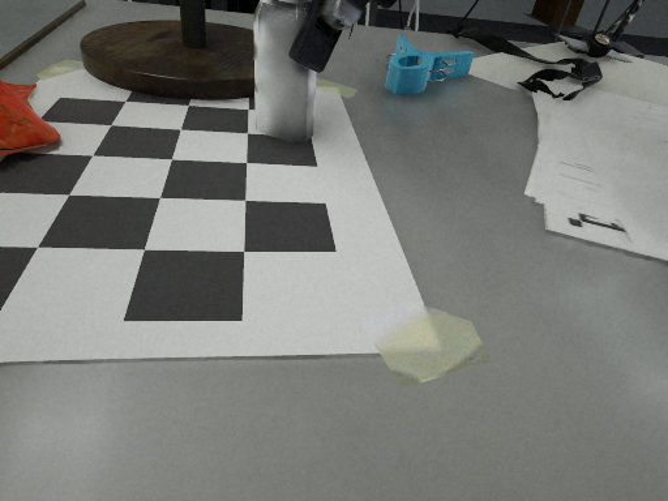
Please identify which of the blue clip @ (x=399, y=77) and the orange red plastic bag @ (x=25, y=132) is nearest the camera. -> orange red plastic bag
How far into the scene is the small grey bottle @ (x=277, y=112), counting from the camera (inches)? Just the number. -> 11.1
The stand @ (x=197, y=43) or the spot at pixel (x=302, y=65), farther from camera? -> stand @ (x=197, y=43)
